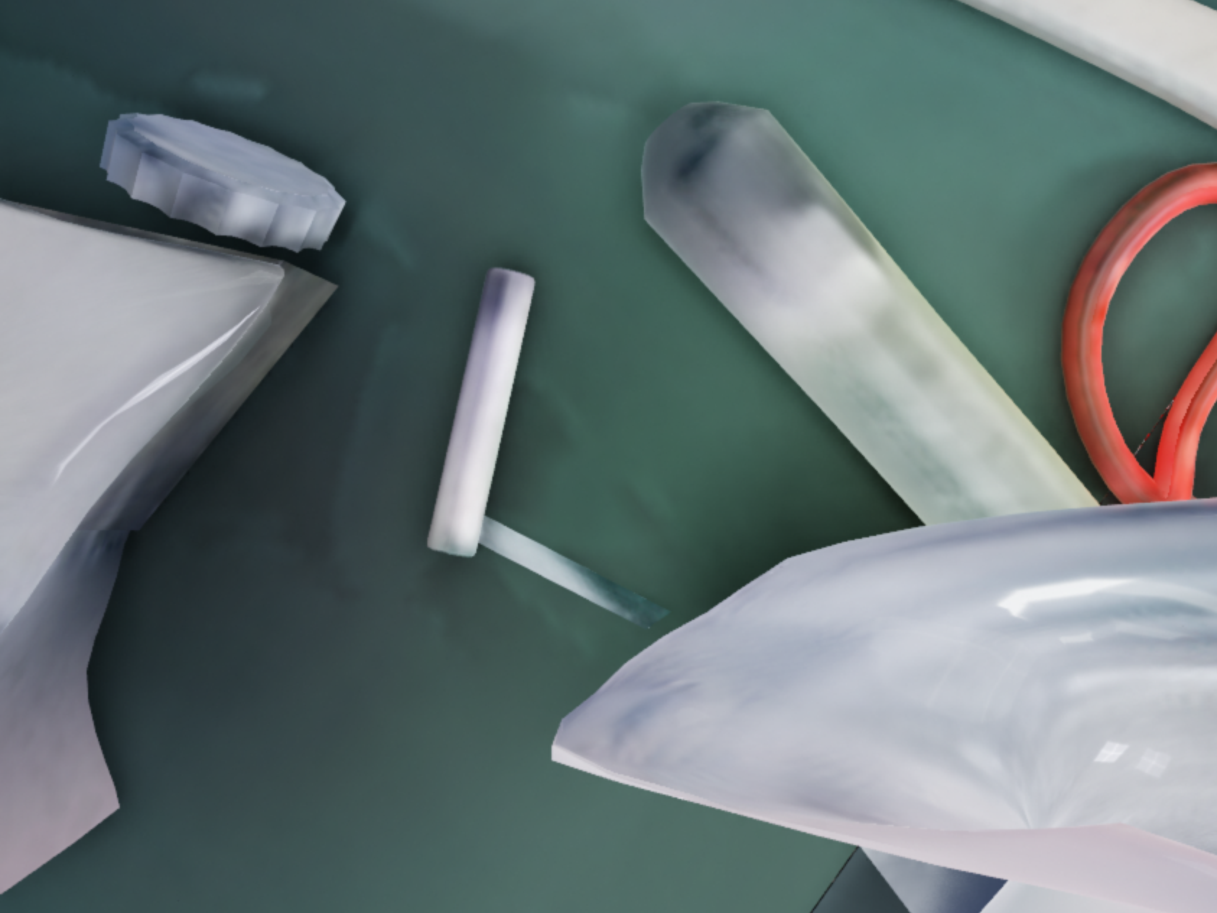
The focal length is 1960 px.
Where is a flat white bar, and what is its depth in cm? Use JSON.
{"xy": [1093, 13], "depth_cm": 53.2}
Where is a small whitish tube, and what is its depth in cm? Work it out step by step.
Pixel: (498, 311)
Opposite edges: (449, 554), (512, 270)
Size in the image = sqrt((512 - 449)**2 + (554 - 270)**2) = 291 px
True size ~ 8.1 cm
Depth = focal length * true size / size in the image = 1960 * 8.1 / 291 = 54.6 cm
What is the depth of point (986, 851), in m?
0.322
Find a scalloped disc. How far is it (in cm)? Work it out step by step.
Pixel: (194, 188)
Opposite edges: (105, 138), (333, 225)
Size in the image = sqrt((333 - 105)**2 + (225 - 138)**2) = 244 px
True size ~ 6.3 cm
Depth = focal length * true size / size in the image = 1960 * 6.3 / 244 = 50.6 cm
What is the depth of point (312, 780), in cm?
56.1
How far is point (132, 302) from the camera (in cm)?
48.5
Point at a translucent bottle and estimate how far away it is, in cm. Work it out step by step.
Pixel: (868, 341)
Opposite edges: (797, 384), (913, 285)
Size in the image = sqrt((913 - 797)**2 + (384 - 285)**2) = 153 px
True size ~ 4.1 cm
Depth = focal length * true size / size in the image = 1960 * 4.1 / 153 = 52.5 cm
